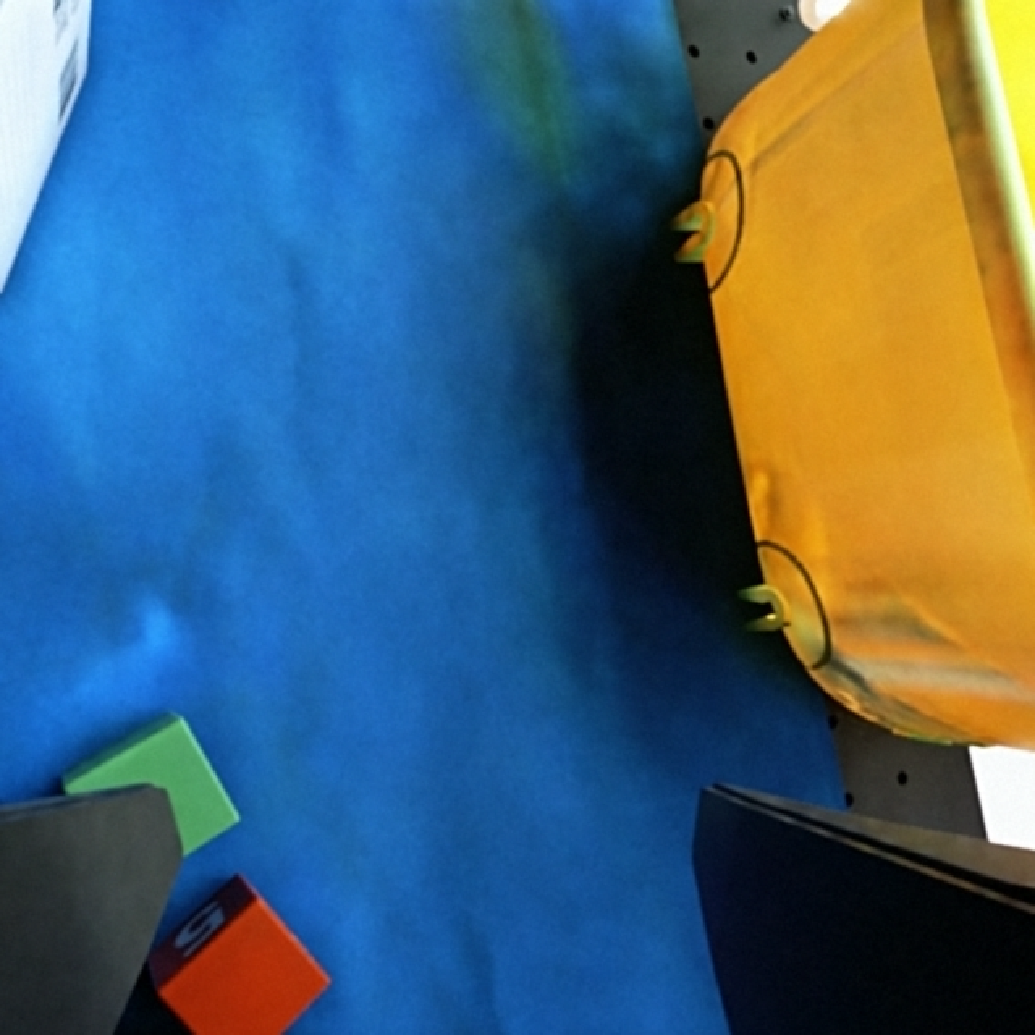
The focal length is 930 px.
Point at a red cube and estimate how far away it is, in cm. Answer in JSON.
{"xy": [214, 992], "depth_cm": 22.1}
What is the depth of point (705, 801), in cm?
10.0
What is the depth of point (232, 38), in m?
0.28
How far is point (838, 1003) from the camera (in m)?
0.06
